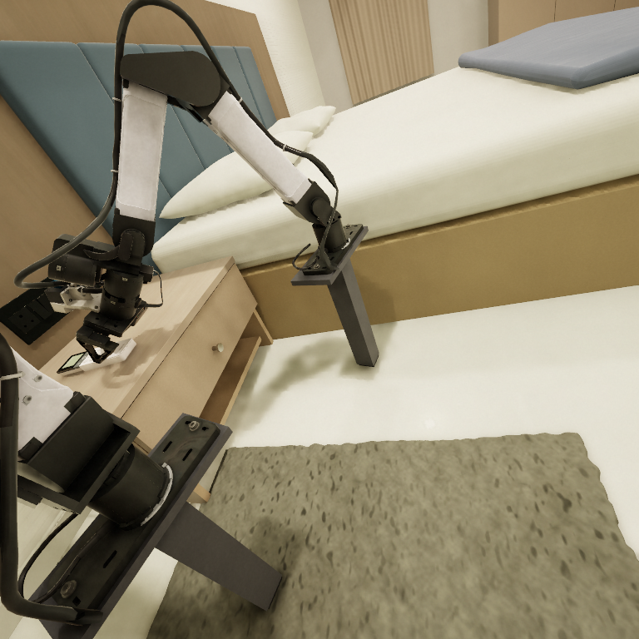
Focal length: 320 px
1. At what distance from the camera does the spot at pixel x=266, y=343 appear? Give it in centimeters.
111.9 centimetres
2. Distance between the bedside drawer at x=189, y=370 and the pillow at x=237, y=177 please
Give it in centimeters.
61.5 centimetres
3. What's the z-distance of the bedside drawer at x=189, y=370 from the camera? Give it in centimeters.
70.4 centimetres
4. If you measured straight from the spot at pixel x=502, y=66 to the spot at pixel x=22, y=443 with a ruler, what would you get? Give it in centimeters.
161.9 centimetres
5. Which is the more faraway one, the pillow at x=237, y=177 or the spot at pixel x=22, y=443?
the pillow at x=237, y=177
